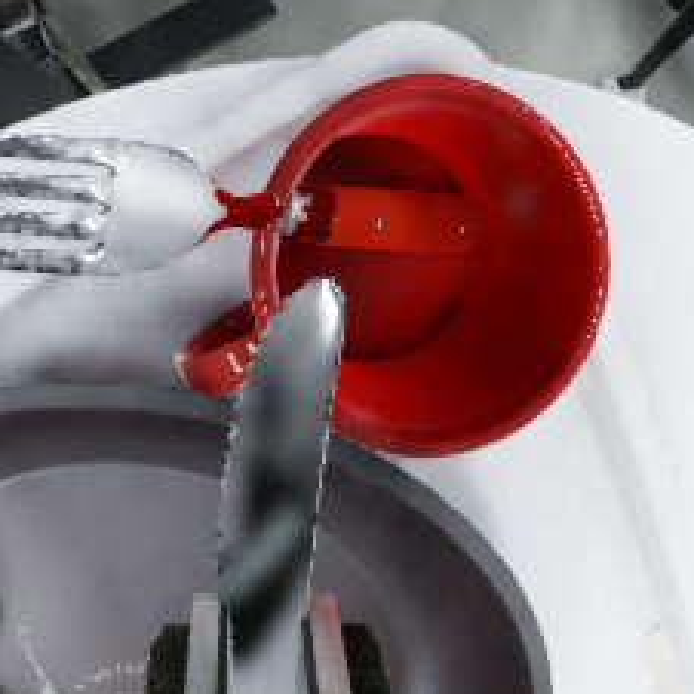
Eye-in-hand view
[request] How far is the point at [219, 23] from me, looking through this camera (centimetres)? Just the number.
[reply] 78.3
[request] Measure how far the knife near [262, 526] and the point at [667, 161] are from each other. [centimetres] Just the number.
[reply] 23.4
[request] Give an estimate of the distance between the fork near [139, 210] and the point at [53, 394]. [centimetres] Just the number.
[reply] 7.5
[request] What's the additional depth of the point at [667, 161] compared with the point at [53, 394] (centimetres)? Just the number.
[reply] 9.0
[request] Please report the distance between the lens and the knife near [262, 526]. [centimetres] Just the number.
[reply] 10.6
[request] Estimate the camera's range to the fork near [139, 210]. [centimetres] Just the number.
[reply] 11.8
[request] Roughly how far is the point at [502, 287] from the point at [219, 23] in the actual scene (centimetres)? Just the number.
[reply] 70.3
